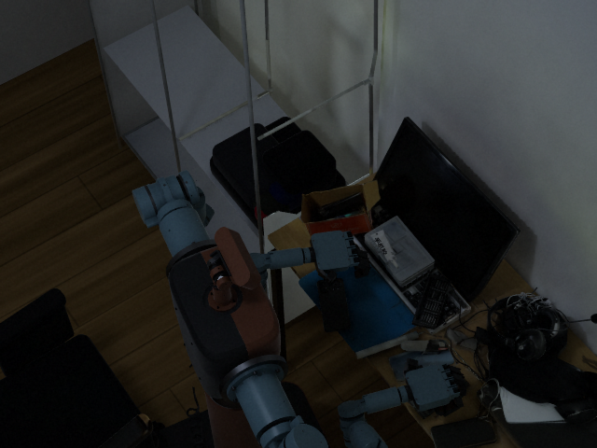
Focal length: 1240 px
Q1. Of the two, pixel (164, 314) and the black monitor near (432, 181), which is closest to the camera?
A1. The black monitor near (432, 181) is in front.

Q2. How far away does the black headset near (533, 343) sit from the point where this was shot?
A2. About 3.21 m from the camera.

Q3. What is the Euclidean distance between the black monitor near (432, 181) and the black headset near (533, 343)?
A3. About 0.53 m, straight-line.

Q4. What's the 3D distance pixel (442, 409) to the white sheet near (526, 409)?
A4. 0.23 m or so.

